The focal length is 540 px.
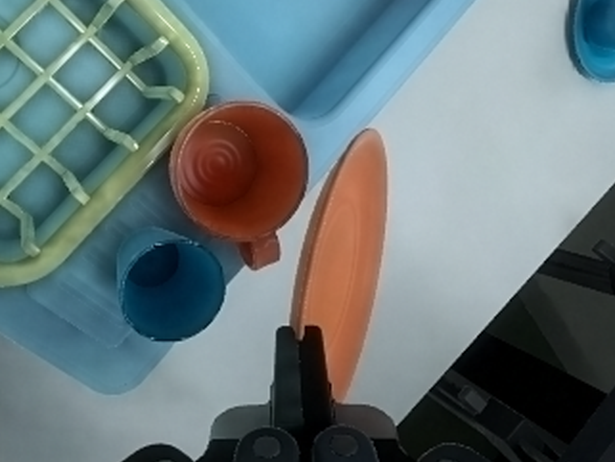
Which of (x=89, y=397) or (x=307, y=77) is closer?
(x=307, y=77)

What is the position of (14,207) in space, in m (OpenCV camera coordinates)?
(-0.151, -0.012, 0.273)

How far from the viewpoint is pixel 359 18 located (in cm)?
34.1

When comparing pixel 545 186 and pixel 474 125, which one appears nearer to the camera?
pixel 474 125

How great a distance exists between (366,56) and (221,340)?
21.9 cm

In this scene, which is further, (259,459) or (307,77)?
(307,77)

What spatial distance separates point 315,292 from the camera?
162 mm

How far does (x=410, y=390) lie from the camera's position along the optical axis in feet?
1.581

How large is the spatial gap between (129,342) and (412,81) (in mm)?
285

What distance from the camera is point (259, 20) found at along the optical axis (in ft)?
1.033

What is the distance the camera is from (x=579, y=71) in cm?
49.4

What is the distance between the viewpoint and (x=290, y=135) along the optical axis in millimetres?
233

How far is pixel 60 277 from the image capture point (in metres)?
0.238

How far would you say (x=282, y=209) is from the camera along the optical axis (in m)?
0.241

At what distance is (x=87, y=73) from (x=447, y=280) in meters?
0.331

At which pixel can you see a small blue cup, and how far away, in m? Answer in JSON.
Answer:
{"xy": [163, 286], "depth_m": 0.253}

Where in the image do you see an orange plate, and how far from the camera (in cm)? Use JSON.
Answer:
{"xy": [357, 242], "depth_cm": 20.6}

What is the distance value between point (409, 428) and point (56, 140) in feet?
3.338

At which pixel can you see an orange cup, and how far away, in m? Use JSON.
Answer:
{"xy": [221, 169], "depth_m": 0.258}

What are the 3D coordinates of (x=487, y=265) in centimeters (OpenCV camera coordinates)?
(15.9, 3.0, 49.2)
